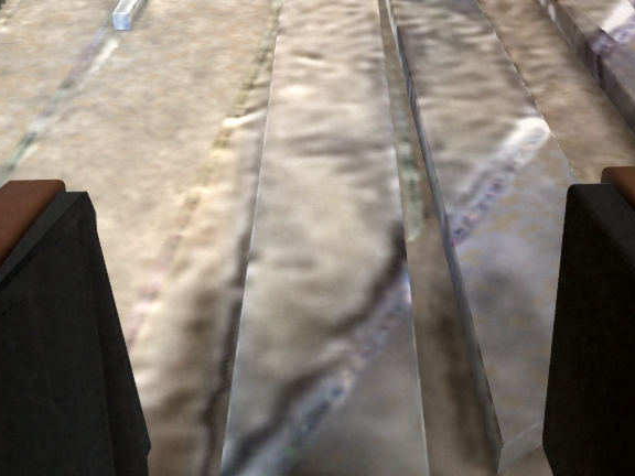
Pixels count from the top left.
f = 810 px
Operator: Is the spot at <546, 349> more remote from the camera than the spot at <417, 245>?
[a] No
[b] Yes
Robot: [a] No
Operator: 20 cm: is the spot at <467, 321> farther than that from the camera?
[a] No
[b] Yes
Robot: [a] No
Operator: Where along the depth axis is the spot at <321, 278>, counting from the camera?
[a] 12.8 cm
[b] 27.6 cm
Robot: [a] 12.8 cm
